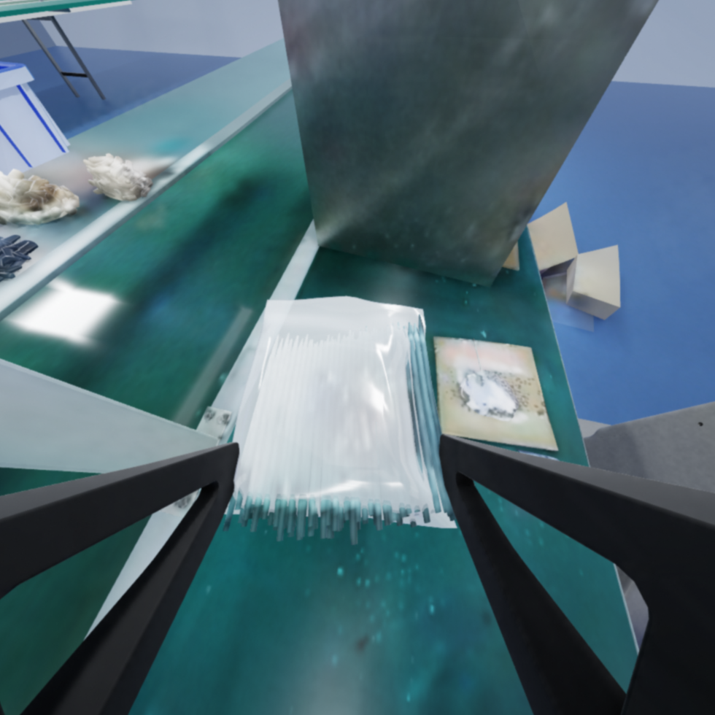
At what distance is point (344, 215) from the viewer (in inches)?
14.50

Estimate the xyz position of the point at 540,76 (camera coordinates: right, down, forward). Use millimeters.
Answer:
(168, -256, 211)

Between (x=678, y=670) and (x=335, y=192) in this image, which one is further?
(x=335, y=192)

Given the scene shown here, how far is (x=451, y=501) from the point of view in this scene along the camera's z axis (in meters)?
0.079

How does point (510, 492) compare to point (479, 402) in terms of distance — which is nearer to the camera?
point (510, 492)

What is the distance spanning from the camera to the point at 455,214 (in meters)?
0.319

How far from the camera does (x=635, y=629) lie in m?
0.466

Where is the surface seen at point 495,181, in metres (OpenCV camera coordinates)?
(0.167, -0.213, 0.278)

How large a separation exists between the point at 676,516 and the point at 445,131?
0.361 m

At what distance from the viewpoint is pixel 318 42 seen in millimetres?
229

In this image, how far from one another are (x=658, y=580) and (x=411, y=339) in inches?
3.77

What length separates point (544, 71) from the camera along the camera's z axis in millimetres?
209

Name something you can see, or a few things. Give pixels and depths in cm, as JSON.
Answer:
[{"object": "cartons", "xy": [592, 294], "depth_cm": 127.2}]

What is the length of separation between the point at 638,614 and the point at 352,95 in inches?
39.38

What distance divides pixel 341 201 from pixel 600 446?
1.866 feet

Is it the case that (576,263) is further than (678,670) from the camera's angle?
Yes

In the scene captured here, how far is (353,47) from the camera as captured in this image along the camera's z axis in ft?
0.741

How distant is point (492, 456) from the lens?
0.058 metres
